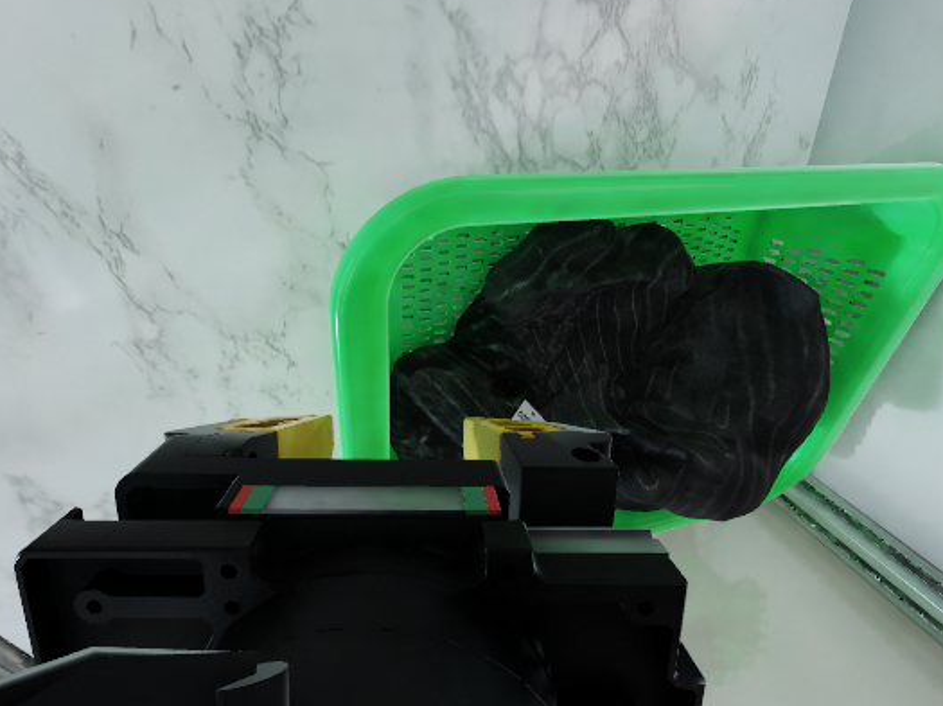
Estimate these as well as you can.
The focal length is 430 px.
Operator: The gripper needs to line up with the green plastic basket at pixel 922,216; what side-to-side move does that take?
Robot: right 303 mm
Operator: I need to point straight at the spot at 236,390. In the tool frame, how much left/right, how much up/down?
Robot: left 115 mm and down 31 mm
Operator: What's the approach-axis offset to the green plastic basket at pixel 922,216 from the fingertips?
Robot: roughly 104 mm
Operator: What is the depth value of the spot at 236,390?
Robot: roughly 290 mm
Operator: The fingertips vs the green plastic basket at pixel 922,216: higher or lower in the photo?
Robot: lower
